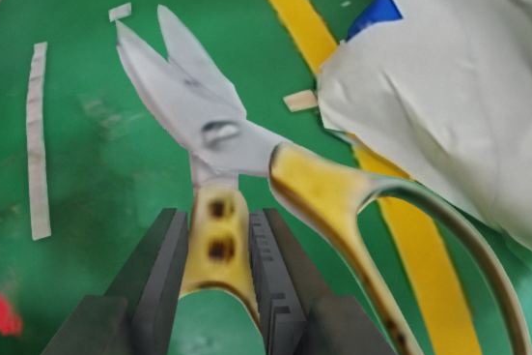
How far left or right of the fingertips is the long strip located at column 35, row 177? Left 18.7 centimetres.
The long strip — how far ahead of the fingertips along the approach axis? 24.6 centimetres.
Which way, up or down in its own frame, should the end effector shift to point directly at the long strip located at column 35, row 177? Down.
